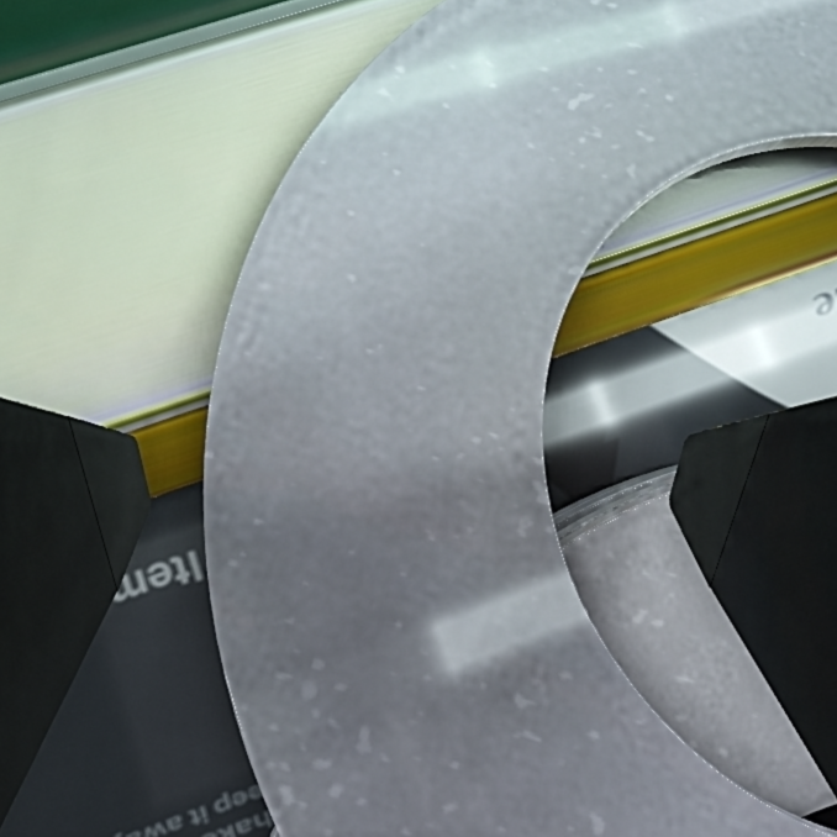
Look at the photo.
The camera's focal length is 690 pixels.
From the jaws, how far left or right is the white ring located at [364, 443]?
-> left 0.6 centimeters
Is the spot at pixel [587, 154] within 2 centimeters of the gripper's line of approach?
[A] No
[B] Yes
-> A
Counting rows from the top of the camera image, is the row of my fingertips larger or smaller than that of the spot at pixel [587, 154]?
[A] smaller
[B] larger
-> B
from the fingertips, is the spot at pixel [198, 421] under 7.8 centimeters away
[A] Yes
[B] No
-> A
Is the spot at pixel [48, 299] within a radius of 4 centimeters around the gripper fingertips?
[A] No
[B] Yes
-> A
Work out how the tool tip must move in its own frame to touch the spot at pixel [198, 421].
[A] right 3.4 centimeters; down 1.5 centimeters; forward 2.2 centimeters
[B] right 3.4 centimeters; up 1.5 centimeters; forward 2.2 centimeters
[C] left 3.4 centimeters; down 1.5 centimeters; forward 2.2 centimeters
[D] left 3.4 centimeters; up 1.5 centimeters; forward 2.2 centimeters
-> C
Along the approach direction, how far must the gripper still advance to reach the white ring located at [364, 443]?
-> 0.7 centimeters
